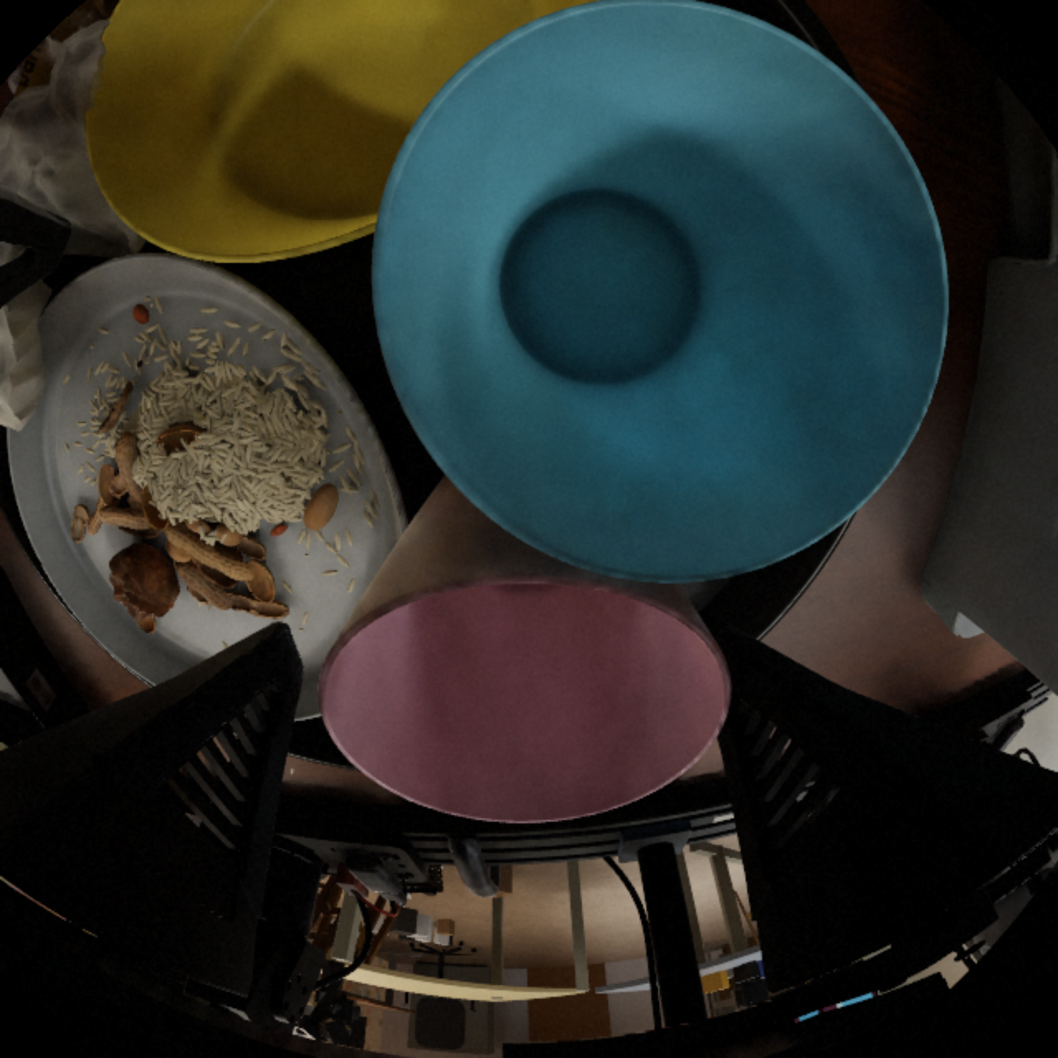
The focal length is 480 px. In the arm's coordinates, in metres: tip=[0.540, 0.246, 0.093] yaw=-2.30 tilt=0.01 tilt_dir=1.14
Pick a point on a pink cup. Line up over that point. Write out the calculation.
Pink cup: at (453, 627)
Spot straight below the gripper: (507, 519)
Offset right in the picture ~ -0.015 m
Offset up in the picture ~ -0.024 m
Picture right, in the arm's axes = (cos(yaw), sin(yaw)) = (cos(-2.30), sin(-2.30)) = (-0.666, -0.746)
Picture up, in the arm's axes = (-sin(yaw), cos(yaw)) = (0.746, -0.666)
Move = offset right * picture right + offset up * picture up = -0.015 * (-0.666, -0.746) + (-0.024) * (0.746, -0.666) = (-0.008, 0.027) m
Goal = tip + move = (0.540, 0.246) + (-0.008, 0.027) = (0.532, 0.273) m
Length of the move = sqrt((-0.008)**2 + 0.027**2) = 0.028 m
Lined up before moving (within 0.02 m)? 0.028 >= 0.02, so no
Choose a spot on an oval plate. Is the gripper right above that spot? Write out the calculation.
Oval plate: at (83, 572)
Spot straight below the gripper: (507, 519)
Offset right in the picture ~ -0.198 m
Offset up in the picture ~ -0.029 m
Picture right, in the arm's axes = (cos(yaw), sin(yaw)) = (cos(-2.30), sin(-2.30)) = (-0.666, -0.746)
Picture up, in the arm's axes = (-sin(yaw), cos(yaw)) = (0.746, -0.666)
Move = offset right * picture right + offset up * picture up = -0.198 * (-0.666, -0.746) + (-0.029) * (0.746, -0.666) = (0.110, 0.167) m
Goal = tip + move = (0.540, 0.246) + (0.110, 0.167) = (0.650, 0.413) m
Length of the move = sqrt(0.110**2 + 0.167**2) = 0.200 m
Lined up (within 0.02 m)? 0.200 >= 0.02, so no
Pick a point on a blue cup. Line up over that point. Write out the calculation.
Blue cup: at (600, 351)
Spot straight below the gripper: (507, 519)
Offset right in the picture ~ 0.025 m
Offset up in the picture ~ 0.053 m
Picture right, in the arm's axes = (cos(yaw), sin(yaw)) = (cos(-2.30), sin(-2.30)) = (-0.666, -0.746)
Picture up, in the arm's axes = (-sin(yaw), cos(yaw)) = (0.746, -0.666)
Move = offset right * picture right + offset up * picture up = 0.025 * (-0.666, -0.746) + 0.053 * (0.746, -0.666) = (0.023, -0.054) m
Goal = tip + move = (0.540, 0.246) + (0.023, -0.054) = (0.563, 0.192) m
Length of the move = sqrt(0.023**2 + (-0.054)**2) = 0.059 m
Lined up before moving (within 0.02 m)? 0.059 >= 0.02, so no
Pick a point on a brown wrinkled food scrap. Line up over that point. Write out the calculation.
Brown wrinkled food scrap: at (146, 582)
Spot straight below the gripper: (507, 519)
Offset right in the picture ~ -0.136 m
Offset up in the picture ~ -0.019 m
Picture right, in the arm's axes = (cos(yaw), sin(yaw)) = (cos(-2.30), sin(-2.30)) = (-0.666, -0.746)
Picture up, in the arm's axes = (-sin(yaw), cos(yaw)) = (0.746, -0.666)
Move = offset right * picture right + offset up * picture up = -0.136 * (-0.666, -0.746) + (-0.019) * (0.746, -0.666) = (0.076, 0.114) m
Goal = tip + move = (0.540, 0.246) + (0.076, 0.114) = (0.616, 0.360) m
Length of the move = sqrt(0.076**2 + 0.114**2) = 0.137 m
Lined up before moving (within 0.02 m)? 0.137 >= 0.02, so no
